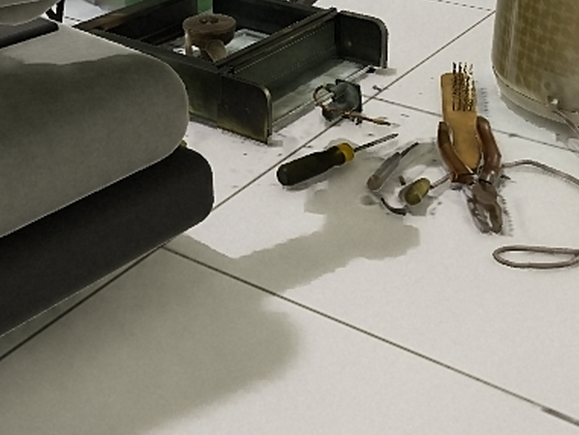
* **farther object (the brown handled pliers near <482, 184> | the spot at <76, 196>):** the brown handled pliers near <482, 184>
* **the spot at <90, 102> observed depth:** 619 millimetres
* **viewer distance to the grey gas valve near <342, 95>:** 1024 millimetres
